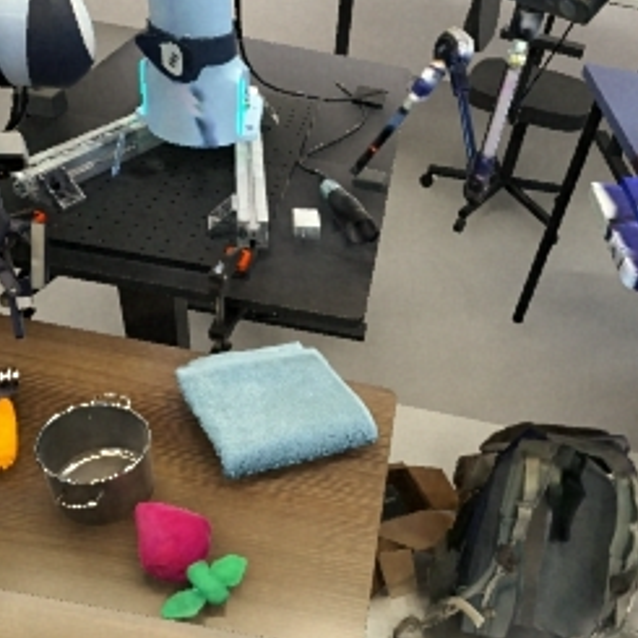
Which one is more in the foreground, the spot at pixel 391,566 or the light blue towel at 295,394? The light blue towel at 295,394
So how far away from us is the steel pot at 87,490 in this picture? 54.5 cm
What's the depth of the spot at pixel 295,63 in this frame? 153.6 cm
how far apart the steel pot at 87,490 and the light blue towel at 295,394 24.0 cm
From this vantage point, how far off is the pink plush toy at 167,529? 53.1 cm
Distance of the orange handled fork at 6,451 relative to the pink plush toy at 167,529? 19.0 cm
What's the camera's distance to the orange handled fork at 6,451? 61.3 cm
